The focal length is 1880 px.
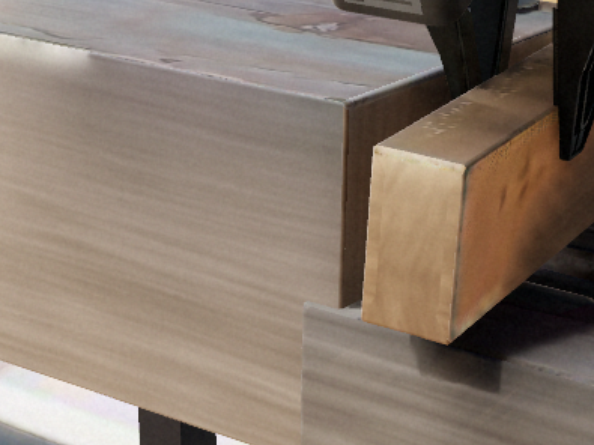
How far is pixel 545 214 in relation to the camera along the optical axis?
24.62 inches

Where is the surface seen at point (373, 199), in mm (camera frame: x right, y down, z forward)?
(23, -7, 571)

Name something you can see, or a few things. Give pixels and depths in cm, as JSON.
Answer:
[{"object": "wooden block", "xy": [441, 211], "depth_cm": 56.0}]

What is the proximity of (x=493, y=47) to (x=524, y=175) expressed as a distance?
0.062 m

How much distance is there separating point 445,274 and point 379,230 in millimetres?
25

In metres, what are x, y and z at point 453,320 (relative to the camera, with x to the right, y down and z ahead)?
(0.047, 0.030, 0.571)

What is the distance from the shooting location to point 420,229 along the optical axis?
56.5 centimetres

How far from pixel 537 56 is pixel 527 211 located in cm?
8.0

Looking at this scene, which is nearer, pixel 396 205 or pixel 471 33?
pixel 396 205

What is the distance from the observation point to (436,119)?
59.2 cm

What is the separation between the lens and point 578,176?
25.49 inches

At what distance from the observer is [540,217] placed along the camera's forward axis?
2.041 ft

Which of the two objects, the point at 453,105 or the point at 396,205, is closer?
the point at 396,205

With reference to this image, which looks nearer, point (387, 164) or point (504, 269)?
point (387, 164)

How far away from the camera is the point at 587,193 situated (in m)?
0.661

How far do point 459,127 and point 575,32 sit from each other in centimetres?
4.7

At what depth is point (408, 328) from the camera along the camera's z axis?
578mm

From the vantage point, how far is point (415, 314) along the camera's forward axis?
0.575 m
